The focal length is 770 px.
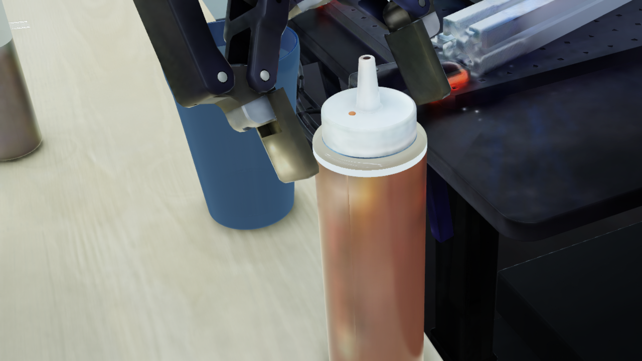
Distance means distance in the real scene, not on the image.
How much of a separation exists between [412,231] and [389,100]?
0.189ft

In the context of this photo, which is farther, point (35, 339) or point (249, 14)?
point (35, 339)

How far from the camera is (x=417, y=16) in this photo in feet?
1.144

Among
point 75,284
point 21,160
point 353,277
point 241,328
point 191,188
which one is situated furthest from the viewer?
point 21,160

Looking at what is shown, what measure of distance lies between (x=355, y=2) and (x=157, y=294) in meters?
0.217

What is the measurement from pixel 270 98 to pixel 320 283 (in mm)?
186

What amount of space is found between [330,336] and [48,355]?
164 millimetres

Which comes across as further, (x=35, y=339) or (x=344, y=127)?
(x=35, y=339)

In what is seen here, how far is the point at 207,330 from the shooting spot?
432mm

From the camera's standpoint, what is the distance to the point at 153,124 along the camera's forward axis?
0.643 meters

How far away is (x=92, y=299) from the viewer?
461 millimetres

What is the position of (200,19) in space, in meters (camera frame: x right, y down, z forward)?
(-0.044, -0.059, 0.282)

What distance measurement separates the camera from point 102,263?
1.606ft

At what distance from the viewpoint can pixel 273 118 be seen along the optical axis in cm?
30.2

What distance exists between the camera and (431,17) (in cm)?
35.7

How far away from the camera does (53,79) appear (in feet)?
2.400

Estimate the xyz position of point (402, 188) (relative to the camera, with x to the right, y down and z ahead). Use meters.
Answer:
(0.034, 0.003, 0.315)

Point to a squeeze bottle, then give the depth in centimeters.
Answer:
(356, 232), 32.5 centimeters
